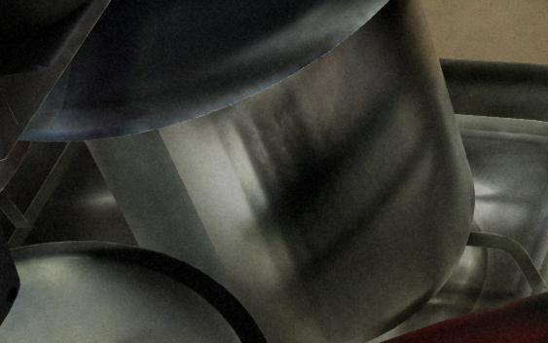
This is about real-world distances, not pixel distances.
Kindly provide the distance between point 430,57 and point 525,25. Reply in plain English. Between point 430,57 and point 525,25, the distance is 1490 mm.
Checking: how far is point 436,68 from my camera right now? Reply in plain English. The camera depth at point 436,68 is 684 mm.
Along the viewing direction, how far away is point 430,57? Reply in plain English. Point 430,57 appears at a camera distance of 676 mm.
